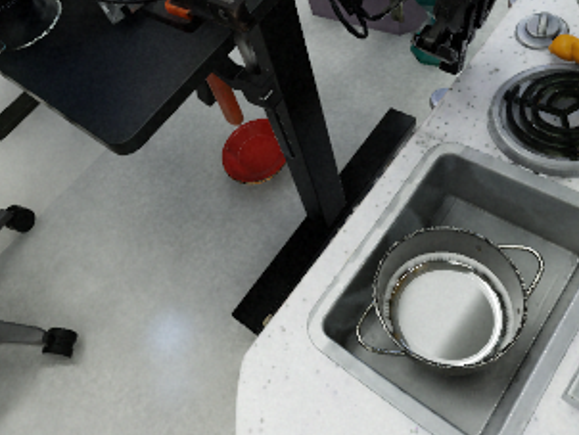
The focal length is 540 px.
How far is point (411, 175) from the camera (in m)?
0.55
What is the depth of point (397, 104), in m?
1.31
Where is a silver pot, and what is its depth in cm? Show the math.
Location: (445, 315)
Edges: (426, 369), (472, 232)
Span in the image = sqrt((472 - 426)^2 + (369 - 232)^2) = 145 px
Actual span ≈ 13.3 cm
Depth = focal length * actual span / span in the image = 540 * 13.3 / 145 = 49.5 cm
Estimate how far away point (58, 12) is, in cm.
63.4
